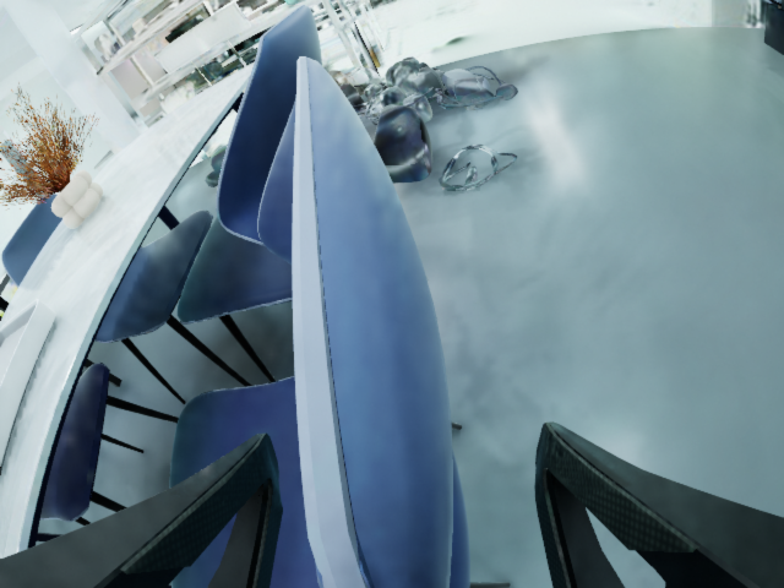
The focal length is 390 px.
The spot at pixel (x=304, y=114): how do the jaws need to move on all three axes to get there?
a: left by 3.2 centimetres / down by 8.5 centimetres / forward by 5.7 centimetres b: right by 3.2 centimetres / down by 8.5 centimetres / forward by 5.7 centimetres c: left by 3.2 centimetres / up by 8.5 centimetres / forward by 5.7 centimetres d: right by 3.2 centimetres / up by 8.5 centimetres / forward by 5.7 centimetres
c
The spot at pixel (x=14, y=486): how do the jaws need to move on all three axes to get there?
a: right by 36.1 centimetres / up by 17.3 centimetres / forward by 5.6 centimetres b: right by 36.1 centimetres / down by 17.3 centimetres / forward by 5.6 centimetres c: left by 36.1 centimetres / up by 17.3 centimetres / forward by 5.6 centimetres d: left by 36.1 centimetres / down by 17.3 centimetres / forward by 5.6 centimetres
d
The spot at pixel (x=32, y=482): how do the jaws need to move on all three axes to get there?
a: right by 31.0 centimetres / up by 15.0 centimetres / forward by 5.7 centimetres b: right by 31.0 centimetres / down by 15.0 centimetres / forward by 5.7 centimetres c: left by 31.0 centimetres / down by 15.0 centimetres / forward by 5.7 centimetres d: left by 31.0 centimetres / up by 15.0 centimetres / forward by 5.7 centimetres
c
